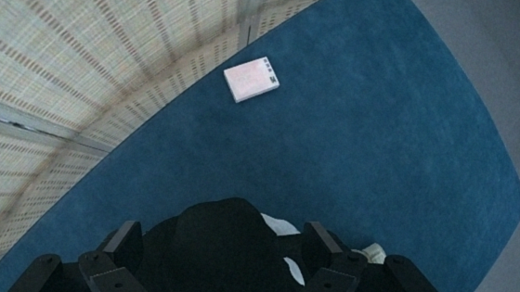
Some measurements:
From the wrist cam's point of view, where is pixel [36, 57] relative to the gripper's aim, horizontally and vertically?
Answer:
273 mm to the left, 155 mm up
